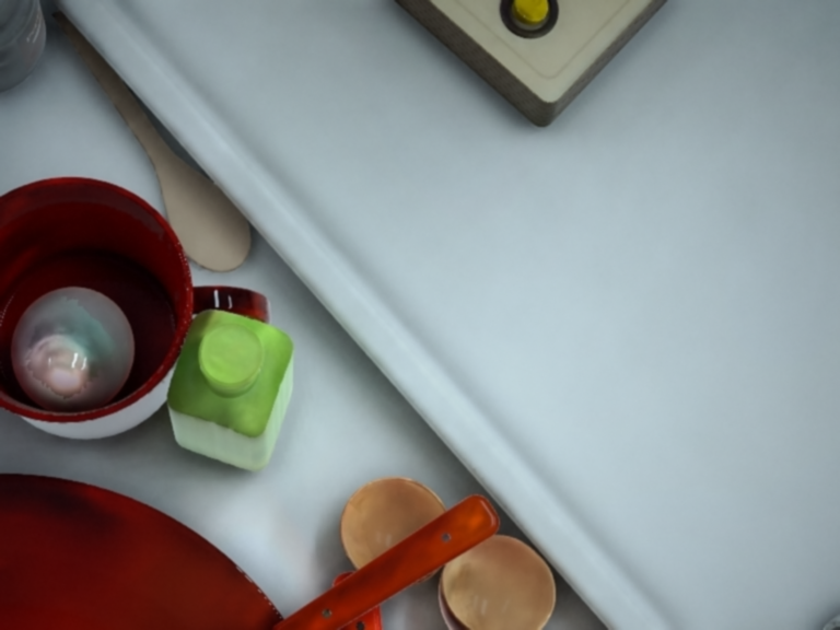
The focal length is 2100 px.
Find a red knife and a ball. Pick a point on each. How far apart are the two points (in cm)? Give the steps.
Red knife: at (362, 592), depth ~ 77.8 cm
Ball: at (71, 345), depth ~ 76.5 cm
Gap in the image plane ~ 14.0 cm
Depth gap = 77.8 - 76.5 = 1.3 cm
Straight-line distance = sqrt(gap in the image plane**2 + depth gap**2) = sqrt(14.0**2 + 1.3**2) = 14.1 cm
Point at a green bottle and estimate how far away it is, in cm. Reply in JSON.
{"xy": [218, 380], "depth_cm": 70.6}
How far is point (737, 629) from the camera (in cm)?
81.6
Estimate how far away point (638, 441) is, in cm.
83.0
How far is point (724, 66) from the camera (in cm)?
86.7
